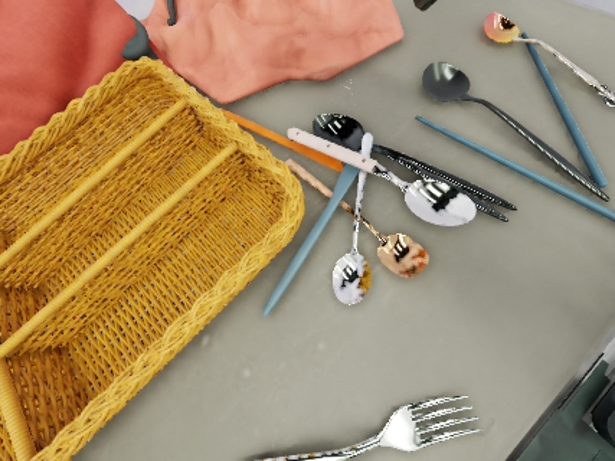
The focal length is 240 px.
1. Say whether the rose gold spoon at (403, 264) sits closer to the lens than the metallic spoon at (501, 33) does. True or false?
True.
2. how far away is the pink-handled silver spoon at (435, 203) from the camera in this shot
8.2 inches.
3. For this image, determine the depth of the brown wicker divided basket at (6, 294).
9.5 inches.
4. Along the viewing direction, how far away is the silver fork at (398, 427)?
6.6 inches.
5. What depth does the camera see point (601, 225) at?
7.4 inches.
